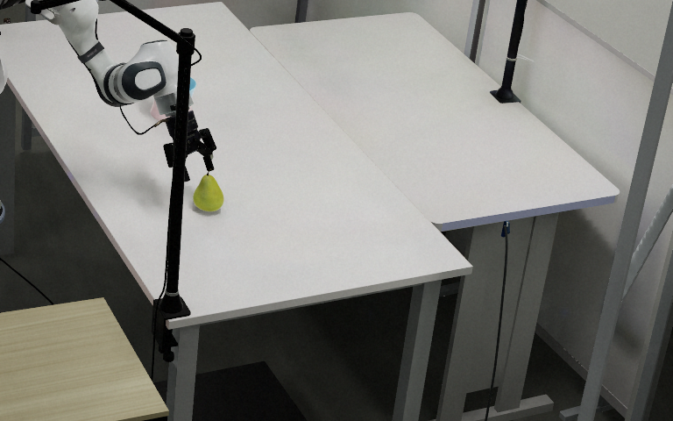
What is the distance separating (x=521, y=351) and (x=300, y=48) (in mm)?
1144

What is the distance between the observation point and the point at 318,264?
4063 mm

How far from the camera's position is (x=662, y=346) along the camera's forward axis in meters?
4.64

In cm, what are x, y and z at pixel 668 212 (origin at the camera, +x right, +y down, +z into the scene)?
(75.9, 0.5, 384.2)

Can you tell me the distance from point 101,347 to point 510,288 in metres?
1.32

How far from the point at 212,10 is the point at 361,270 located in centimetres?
149.7

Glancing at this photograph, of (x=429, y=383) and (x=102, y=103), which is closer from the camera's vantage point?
(x=102, y=103)

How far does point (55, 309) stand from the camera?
3887 millimetres

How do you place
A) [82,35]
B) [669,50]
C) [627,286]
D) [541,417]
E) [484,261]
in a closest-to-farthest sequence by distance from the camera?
[669,50], [627,286], [82,35], [484,261], [541,417]

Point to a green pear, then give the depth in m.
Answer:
(207, 202), 4.184 m

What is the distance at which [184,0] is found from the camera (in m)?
5.83

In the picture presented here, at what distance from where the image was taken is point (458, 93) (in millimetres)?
4955

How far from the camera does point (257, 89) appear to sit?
4.83 m

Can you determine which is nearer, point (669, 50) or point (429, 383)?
point (669, 50)

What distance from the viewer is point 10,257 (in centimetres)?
532.0

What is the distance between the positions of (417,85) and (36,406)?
182.8 cm

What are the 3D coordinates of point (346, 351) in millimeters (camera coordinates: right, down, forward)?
(31, 426, 5079)

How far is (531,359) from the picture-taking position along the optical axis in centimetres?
514.9
